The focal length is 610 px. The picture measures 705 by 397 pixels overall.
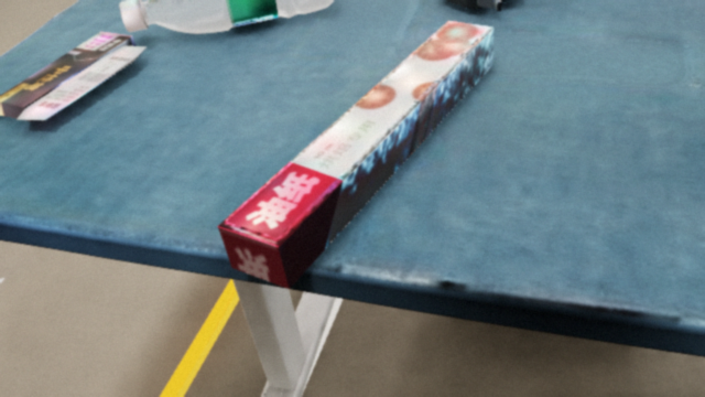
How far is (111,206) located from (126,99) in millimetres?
163

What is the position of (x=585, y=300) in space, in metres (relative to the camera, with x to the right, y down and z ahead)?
(0.134, 0.059, 0.354)

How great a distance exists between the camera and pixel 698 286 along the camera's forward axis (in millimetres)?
353

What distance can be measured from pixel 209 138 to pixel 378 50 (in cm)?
19.7

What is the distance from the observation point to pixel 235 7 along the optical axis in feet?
2.12

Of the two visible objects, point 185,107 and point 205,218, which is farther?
point 185,107

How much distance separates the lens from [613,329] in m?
0.35

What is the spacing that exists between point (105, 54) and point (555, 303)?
20.16 inches

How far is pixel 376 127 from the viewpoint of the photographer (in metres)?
0.44

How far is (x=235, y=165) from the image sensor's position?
1.609 feet

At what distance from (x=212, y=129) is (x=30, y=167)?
0.508 ft

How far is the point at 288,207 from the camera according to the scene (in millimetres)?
384

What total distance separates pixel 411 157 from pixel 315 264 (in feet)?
0.41

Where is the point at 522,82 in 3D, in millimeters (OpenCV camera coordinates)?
(149, -102, 539)

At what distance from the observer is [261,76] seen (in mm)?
597

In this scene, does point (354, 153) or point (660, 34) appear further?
point (660, 34)

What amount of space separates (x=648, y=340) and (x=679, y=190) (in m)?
0.12

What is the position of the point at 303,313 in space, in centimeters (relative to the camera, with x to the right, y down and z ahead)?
(-10.2, 23.9, 127.5)

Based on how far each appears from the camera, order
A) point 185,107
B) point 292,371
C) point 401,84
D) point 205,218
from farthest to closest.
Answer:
1. point 292,371
2. point 185,107
3. point 401,84
4. point 205,218

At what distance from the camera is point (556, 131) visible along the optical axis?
479 mm

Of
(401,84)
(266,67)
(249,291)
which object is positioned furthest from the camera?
(249,291)

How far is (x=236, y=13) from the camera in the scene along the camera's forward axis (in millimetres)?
651

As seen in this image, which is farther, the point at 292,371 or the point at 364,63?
the point at 292,371
